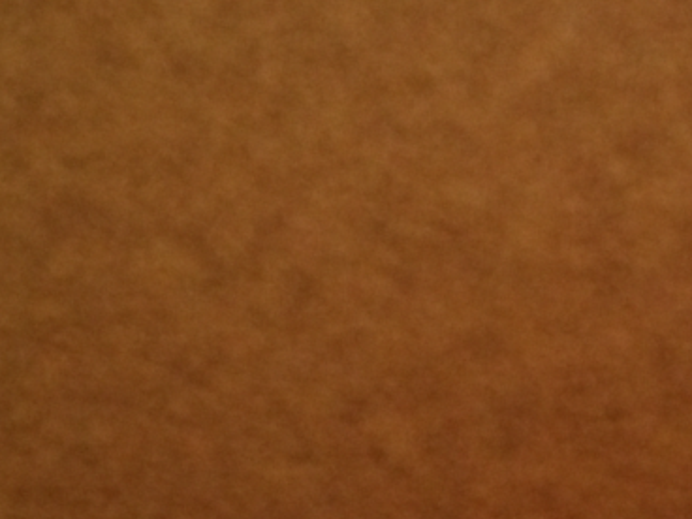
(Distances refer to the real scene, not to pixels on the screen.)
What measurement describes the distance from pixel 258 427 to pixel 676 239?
76mm

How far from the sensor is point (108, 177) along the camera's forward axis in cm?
29.0

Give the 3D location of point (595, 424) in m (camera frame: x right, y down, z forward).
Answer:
(0.037, 0.025, 0.299)

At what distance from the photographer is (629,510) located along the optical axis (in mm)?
309

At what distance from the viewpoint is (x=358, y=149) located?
0.912ft

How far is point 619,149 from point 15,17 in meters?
0.084

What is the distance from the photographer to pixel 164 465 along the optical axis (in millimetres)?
323

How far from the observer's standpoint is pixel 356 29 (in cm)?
26.6

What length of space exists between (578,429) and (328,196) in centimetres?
5.4

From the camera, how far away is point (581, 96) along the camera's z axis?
26.5 centimetres

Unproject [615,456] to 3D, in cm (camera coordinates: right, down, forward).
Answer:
(4.1, 3.0, 30.2)

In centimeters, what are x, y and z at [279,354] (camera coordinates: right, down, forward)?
(-1.0, 1.4, 30.4)

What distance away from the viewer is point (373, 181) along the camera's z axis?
11.05 inches

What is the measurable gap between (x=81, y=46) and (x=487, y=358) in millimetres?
74

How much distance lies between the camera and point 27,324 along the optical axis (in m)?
0.311

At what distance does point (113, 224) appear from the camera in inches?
11.63
